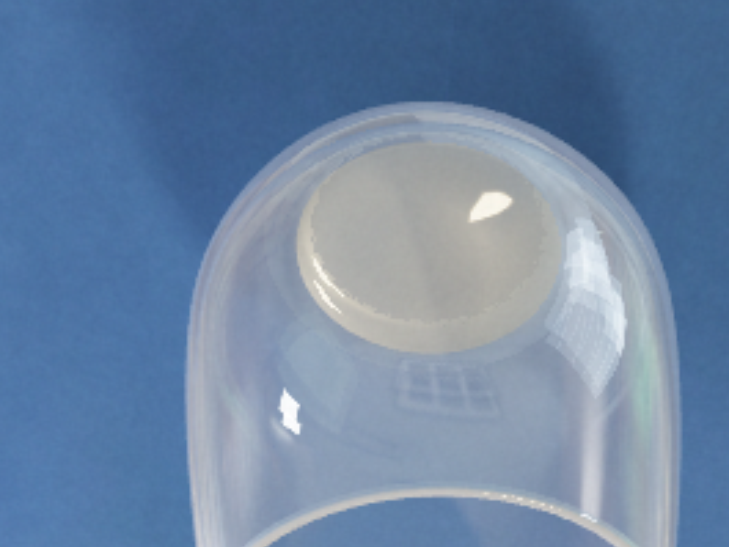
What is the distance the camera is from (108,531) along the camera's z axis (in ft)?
1.121

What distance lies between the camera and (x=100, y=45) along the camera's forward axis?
0.833ft

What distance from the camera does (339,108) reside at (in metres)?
0.258

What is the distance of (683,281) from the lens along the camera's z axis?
278 millimetres

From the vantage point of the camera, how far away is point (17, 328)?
30.0 centimetres

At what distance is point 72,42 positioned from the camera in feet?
0.834

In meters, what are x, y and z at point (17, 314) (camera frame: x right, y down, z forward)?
(-0.078, 0.009, 0.298)

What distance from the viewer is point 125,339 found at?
300 mm

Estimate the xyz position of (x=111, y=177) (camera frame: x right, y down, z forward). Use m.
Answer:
(-0.052, -0.020, 0.272)

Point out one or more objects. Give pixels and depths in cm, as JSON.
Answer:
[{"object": "glass", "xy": [460, 460], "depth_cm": 17.6}]

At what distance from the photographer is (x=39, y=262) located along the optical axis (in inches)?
11.33
